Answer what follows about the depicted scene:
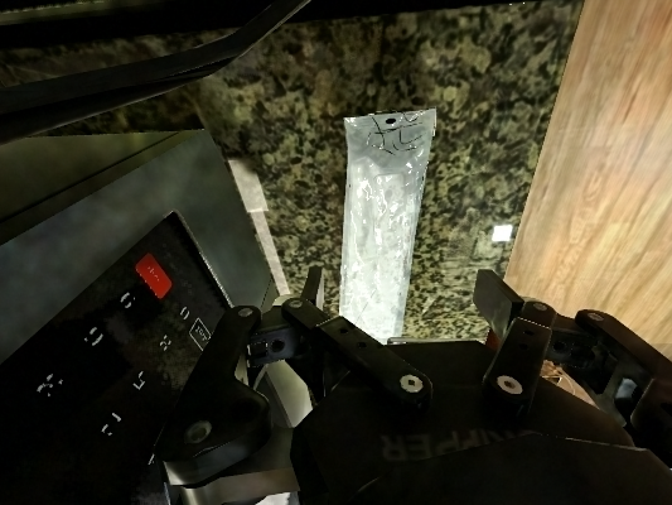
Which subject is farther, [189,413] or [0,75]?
[0,75]

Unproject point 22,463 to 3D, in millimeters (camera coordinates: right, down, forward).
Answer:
(-73, 50, 74)

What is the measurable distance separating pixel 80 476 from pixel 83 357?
0.104 ft

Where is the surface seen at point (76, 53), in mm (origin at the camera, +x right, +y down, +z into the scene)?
(-135, -105, 164)

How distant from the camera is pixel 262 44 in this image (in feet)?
0.49

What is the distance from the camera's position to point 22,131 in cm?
7.7

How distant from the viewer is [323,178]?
0.19 metres

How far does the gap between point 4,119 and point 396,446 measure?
0.390 feet

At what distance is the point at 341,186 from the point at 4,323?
0.516 ft

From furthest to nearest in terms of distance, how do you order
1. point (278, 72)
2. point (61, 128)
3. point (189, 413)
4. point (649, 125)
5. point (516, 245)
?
1. point (516, 245)
2. point (649, 125)
3. point (61, 128)
4. point (278, 72)
5. point (189, 413)

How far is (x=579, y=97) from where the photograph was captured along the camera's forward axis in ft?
2.76

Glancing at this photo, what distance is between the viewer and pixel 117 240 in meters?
0.10

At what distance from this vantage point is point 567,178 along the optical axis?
99.4 centimetres

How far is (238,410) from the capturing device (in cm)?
7.3

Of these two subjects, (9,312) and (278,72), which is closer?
(9,312)

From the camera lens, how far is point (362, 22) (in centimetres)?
14.0

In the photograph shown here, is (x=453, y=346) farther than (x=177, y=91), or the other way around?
(x=177, y=91)

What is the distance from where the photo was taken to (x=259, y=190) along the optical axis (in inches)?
7.91

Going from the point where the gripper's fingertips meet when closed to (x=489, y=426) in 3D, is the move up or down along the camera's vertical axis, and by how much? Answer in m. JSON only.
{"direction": "down", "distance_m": 0.029}

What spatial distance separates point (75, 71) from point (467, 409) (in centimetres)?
24.4

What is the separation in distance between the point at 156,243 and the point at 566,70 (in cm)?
117.3

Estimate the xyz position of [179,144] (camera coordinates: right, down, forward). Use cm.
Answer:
(-6.9, -4.9, 13.6)

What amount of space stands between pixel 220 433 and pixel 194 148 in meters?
0.13

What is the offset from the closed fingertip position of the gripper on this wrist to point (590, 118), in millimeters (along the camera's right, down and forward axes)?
(813, -460, 698)

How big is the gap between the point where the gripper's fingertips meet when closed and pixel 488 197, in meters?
0.09

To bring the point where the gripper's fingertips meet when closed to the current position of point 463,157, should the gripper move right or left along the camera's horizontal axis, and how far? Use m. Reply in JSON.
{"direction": "right", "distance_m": 0.044}

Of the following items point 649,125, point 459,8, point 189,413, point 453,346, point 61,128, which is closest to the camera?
point 189,413
